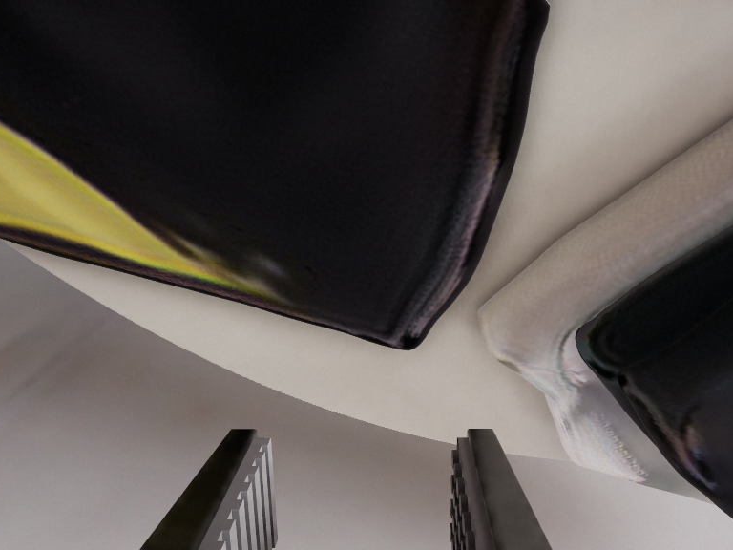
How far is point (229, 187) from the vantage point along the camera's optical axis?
6.55 inches

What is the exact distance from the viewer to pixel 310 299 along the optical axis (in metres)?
0.20

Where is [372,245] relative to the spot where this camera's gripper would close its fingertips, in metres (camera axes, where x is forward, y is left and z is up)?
(0.084, -0.003, 0.050)

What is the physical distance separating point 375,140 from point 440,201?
0.101 feet

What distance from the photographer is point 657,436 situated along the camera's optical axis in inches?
6.40

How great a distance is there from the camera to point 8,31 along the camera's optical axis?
0.488 feet

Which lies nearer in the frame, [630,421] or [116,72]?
[116,72]

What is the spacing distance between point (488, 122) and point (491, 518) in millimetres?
126

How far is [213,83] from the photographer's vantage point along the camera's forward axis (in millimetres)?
153

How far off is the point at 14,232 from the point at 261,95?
0.380 feet

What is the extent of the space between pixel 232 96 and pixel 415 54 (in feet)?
0.18

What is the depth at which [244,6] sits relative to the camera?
14.5cm

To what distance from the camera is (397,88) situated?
15.3 cm

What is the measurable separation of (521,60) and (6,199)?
178 millimetres

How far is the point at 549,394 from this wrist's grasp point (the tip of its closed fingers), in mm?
135

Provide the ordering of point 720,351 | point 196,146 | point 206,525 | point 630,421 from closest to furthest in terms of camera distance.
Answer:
point 206,525
point 720,351
point 196,146
point 630,421

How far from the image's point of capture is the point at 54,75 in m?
0.15

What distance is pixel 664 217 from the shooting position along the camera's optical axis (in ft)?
0.55

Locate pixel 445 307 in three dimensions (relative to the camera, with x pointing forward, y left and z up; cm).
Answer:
(19.9, -3.1, -1.3)

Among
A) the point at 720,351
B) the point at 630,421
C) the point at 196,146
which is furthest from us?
the point at 630,421

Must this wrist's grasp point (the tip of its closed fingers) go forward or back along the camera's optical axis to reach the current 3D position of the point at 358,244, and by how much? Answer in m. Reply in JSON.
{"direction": "forward", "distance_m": 0.083}

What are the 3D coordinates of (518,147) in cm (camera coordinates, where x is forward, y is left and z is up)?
(17.3, -5.3, 4.4)

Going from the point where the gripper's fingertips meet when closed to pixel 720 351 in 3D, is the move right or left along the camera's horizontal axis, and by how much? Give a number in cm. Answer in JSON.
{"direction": "right", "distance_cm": 10.1}

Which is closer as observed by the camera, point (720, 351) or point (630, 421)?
point (720, 351)

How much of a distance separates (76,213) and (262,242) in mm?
65

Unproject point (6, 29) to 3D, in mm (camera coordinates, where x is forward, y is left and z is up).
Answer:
(148, 100, 68)

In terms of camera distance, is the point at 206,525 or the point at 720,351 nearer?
the point at 206,525
